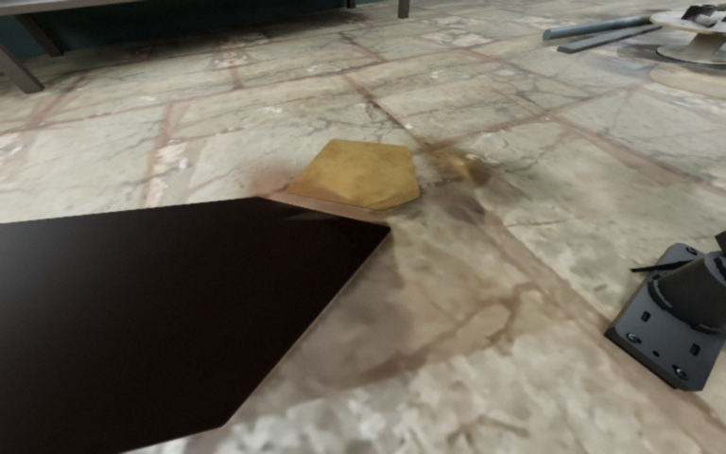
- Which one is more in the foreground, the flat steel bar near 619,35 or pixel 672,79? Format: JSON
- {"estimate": "pixel 672,79"}
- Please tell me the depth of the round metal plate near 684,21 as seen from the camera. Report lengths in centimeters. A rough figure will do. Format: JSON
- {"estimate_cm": 79}
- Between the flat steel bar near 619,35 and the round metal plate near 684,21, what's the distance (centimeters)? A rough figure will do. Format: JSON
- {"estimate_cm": 24}
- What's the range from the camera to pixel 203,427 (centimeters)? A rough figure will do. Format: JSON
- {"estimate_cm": 22}
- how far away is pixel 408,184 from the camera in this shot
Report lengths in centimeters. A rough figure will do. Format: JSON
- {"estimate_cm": 44}
